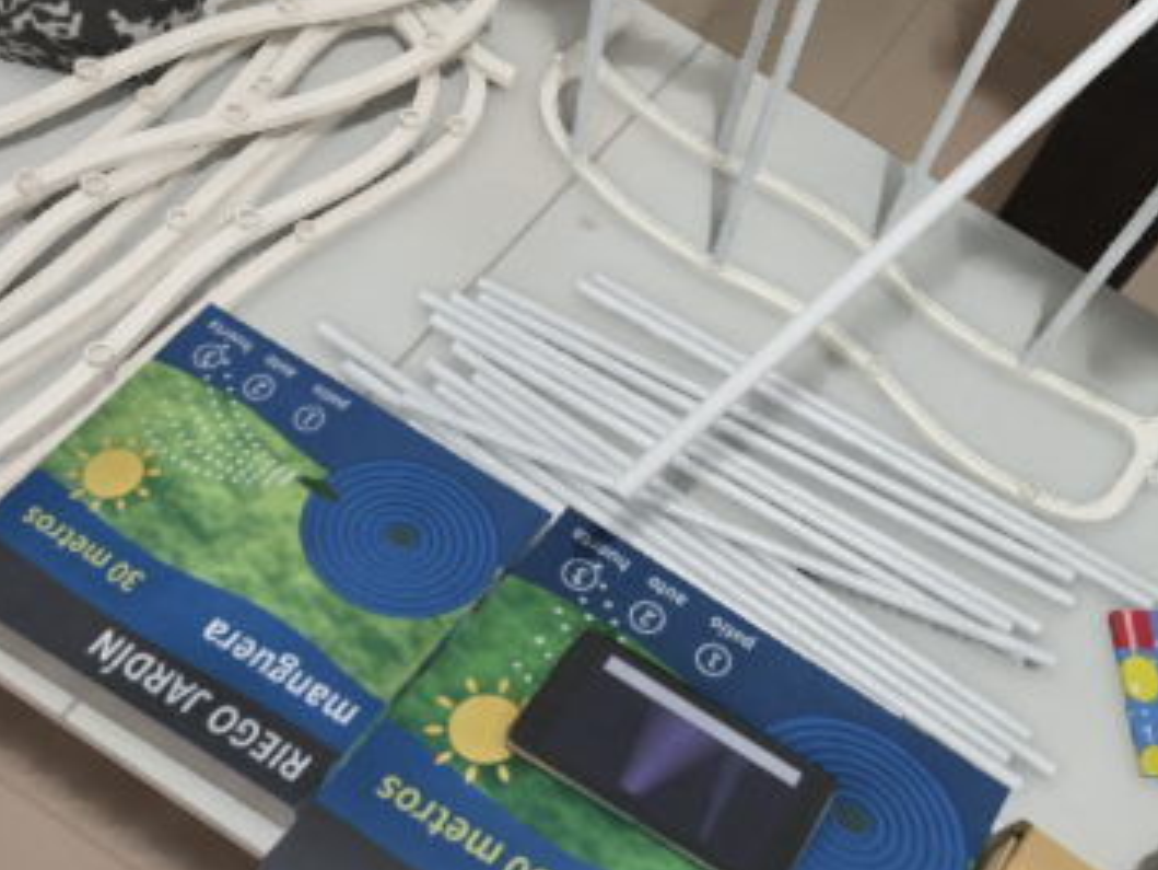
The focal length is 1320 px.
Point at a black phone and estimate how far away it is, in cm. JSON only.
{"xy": [615, 730], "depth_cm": 71.9}
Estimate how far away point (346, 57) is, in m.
1.04
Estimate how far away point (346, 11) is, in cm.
98.5
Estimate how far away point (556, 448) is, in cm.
92.0
